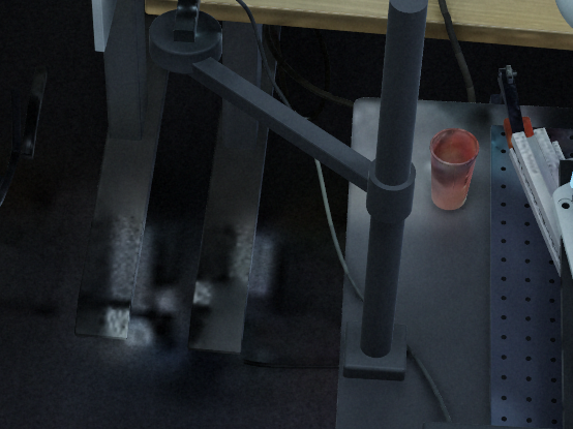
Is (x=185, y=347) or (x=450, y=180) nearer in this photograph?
(x=450, y=180)

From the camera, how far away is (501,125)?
2.501 m

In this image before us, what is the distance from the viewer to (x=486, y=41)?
257.4 cm

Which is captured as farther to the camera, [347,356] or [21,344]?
[21,344]

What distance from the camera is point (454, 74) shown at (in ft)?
11.558

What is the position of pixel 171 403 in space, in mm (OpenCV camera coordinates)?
(-162, 265, 3139)

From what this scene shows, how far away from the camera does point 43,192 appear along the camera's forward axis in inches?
132.35

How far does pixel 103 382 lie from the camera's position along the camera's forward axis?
315.8 centimetres

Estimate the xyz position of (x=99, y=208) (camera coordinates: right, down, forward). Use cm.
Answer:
(-27.5, -0.9, 329.8)

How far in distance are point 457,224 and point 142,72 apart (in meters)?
0.989

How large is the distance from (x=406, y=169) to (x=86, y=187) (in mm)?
1380

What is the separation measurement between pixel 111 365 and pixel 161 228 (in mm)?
252

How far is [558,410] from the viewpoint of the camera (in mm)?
2261

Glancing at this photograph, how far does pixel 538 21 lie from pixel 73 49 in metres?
1.161

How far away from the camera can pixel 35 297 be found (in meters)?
3.245

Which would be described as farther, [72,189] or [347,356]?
[72,189]

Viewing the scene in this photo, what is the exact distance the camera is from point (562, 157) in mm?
2417
